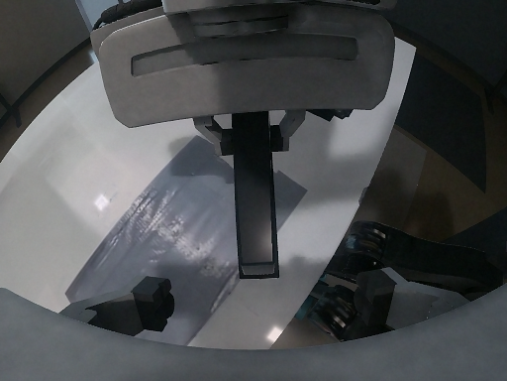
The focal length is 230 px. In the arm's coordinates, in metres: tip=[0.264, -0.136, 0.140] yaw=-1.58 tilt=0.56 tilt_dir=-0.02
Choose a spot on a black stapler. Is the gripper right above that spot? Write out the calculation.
Black stapler: pixel (252, 216)
Spot straight below the gripper: (263, 294)
Offset right in the picture ≈ -0.006 m
Offset up in the picture ≈ 0.053 m
Picture right, in the arm's axes = (cos(yaw), sin(yaw)) = (cos(-1.58), sin(-1.58)) = (-0.009, -1.000)
Picture up, in the arm's axes = (-sin(yaw), cos(yaw)) = (1.000, -0.009)
Move = offset right · picture right + offset up · picture up = -0.006 · (-0.009, -1.000) + 0.053 · (1.000, -0.009) = (0.053, 0.006) m
New position = tip + move = (0.264, -0.136) + (0.053, 0.006) = (0.317, -0.130) m
Length of the move = √(0.053² + 0.006²) = 0.053 m
Lined up (within 0.02 m)? 0.053 ≥ 0.02, so no
